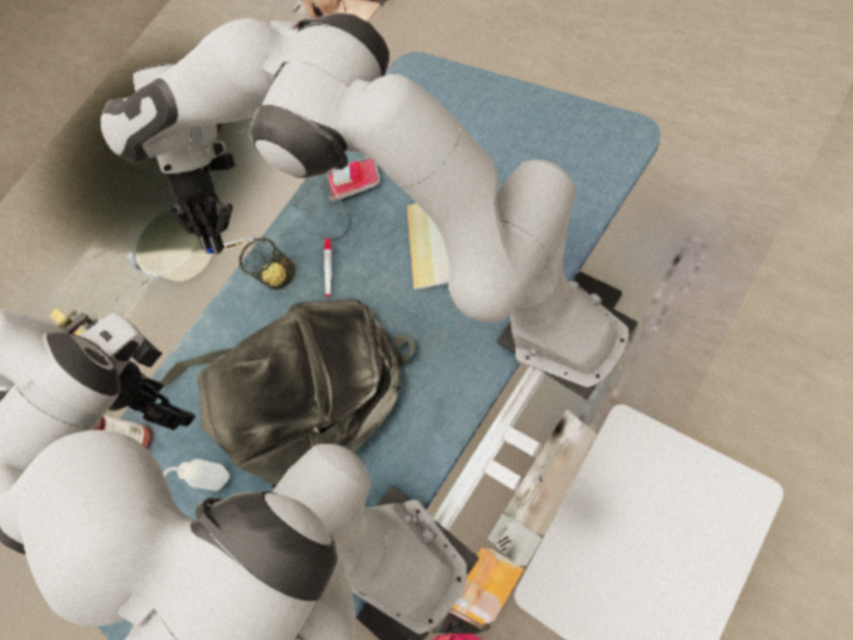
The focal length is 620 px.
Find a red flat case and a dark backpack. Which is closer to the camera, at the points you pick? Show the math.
Red flat case: at (371, 172), depth ≈ 146.6 cm
Dark backpack: at (283, 383), depth ≈ 123.8 cm
Depths: 123.8 < 146.6
Closer: dark backpack
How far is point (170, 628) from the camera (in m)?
0.45
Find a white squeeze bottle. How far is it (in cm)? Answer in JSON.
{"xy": [207, 475], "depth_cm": 120.4}
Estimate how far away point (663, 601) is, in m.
1.45
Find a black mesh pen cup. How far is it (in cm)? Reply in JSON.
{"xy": [285, 259], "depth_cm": 138.8}
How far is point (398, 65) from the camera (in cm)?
160.0
